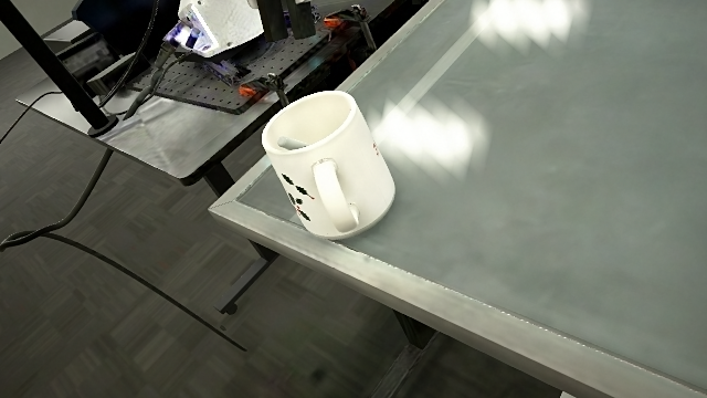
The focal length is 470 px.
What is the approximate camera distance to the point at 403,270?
38.9 centimetres

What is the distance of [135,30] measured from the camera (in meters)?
1.092

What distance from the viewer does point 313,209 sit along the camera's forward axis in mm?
414

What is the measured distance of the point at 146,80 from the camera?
3.254 feet

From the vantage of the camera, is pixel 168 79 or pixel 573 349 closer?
pixel 573 349

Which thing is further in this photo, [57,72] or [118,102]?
[118,102]

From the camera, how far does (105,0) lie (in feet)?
3.389

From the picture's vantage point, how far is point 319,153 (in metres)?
0.375

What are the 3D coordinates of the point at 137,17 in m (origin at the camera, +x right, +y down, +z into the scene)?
(-0.501, -0.421, 1.088)

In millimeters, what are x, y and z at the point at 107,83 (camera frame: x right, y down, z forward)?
(-506, -238, 967)

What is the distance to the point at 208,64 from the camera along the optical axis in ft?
2.795

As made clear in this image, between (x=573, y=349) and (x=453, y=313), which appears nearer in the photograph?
(x=573, y=349)

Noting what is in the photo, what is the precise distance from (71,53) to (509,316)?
1067mm

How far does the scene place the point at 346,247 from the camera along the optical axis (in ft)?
1.413

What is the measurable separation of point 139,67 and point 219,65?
0.274m

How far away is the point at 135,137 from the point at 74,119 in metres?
0.289

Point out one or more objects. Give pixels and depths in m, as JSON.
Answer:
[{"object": "white mug", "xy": [343, 160], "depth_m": 0.385}]

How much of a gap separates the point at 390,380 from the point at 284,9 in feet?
3.480
